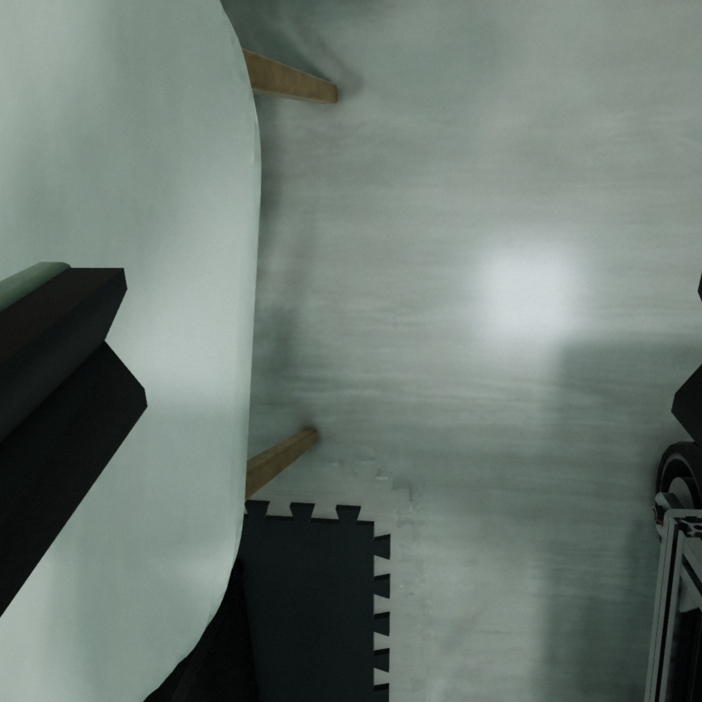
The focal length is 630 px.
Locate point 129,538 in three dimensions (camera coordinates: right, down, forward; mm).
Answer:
(-106, 90, 307)

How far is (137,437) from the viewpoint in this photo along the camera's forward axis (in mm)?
297

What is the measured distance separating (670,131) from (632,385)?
26.3cm

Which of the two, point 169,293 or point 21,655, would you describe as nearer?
point 169,293

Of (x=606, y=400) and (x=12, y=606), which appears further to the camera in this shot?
(x=606, y=400)

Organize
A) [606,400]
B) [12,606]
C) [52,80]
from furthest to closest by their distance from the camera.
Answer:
[606,400] → [12,606] → [52,80]

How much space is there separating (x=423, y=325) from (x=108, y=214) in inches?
17.99

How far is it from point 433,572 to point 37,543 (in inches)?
30.34

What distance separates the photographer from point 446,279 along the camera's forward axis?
67.3 centimetres

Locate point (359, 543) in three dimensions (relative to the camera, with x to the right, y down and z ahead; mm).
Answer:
(11, 234, 769)

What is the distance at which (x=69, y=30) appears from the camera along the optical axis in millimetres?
258

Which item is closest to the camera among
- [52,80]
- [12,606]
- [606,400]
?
[52,80]

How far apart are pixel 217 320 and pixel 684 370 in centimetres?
56.3

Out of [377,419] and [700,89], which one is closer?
[700,89]

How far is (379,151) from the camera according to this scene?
25.38 inches

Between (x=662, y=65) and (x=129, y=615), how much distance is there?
24.85 inches

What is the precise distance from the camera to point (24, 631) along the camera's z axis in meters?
0.31

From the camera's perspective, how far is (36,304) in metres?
0.07

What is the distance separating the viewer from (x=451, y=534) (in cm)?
76.1

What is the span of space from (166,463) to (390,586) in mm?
565

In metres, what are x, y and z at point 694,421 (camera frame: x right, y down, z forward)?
(0.046, 0.009, 0.083)

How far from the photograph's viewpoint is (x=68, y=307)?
0.235ft

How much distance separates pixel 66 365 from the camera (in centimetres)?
7.6
